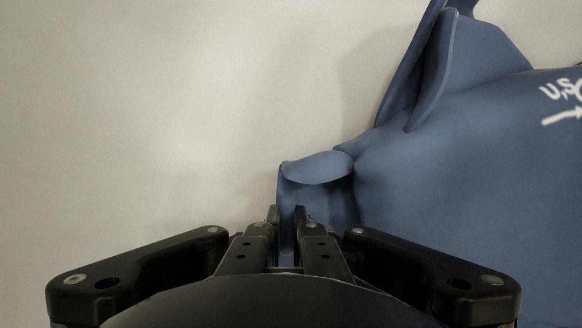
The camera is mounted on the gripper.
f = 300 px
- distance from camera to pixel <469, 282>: 8.0 cm.
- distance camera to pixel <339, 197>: 18.7 cm.
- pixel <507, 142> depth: 14.2 cm.
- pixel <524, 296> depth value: 16.3 cm.
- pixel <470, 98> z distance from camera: 15.5 cm.
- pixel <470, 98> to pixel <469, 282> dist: 11.0 cm.
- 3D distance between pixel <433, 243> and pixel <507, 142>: 6.1 cm.
